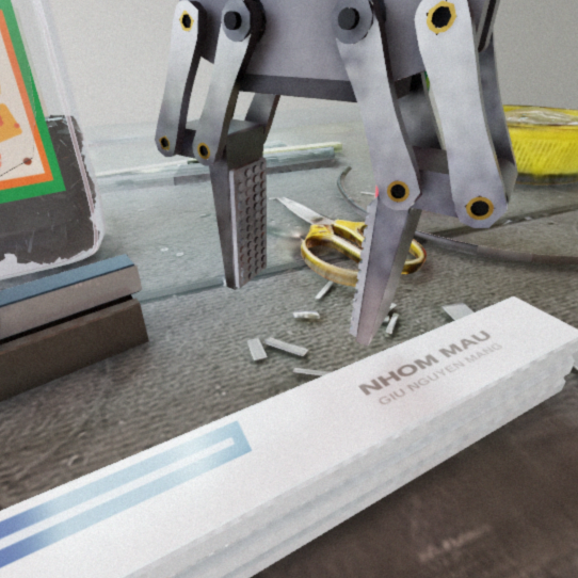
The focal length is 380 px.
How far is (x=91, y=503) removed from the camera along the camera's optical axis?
10.8 cm

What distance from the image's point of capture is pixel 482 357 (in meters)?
0.16

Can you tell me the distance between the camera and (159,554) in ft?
0.32

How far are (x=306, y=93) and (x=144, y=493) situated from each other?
12.3 cm

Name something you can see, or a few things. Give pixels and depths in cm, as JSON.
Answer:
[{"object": "long white bar", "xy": [257, 498], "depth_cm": 11.0}, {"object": "curved grey strip", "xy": [524, 256], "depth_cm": 30.1}, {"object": "yellow handled scissors", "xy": [355, 231], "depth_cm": 33.1}]

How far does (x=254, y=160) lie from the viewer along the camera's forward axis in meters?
0.15

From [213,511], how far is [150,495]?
1.9 centimetres

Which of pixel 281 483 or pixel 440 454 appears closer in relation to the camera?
pixel 281 483

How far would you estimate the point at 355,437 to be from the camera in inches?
4.96

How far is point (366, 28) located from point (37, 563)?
15.1cm

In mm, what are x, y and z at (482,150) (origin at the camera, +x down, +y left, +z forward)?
(-32, -44, 87)

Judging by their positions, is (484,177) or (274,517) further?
(274,517)

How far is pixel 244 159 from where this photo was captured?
0.466 ft

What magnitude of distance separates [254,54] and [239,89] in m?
0.01

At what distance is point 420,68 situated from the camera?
0.290 ft

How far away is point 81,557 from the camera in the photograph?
0.10 m

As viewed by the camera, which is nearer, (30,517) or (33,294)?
(30,517)

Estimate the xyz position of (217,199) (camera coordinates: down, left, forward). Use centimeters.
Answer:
(-3.6, 2.9, 14.6)
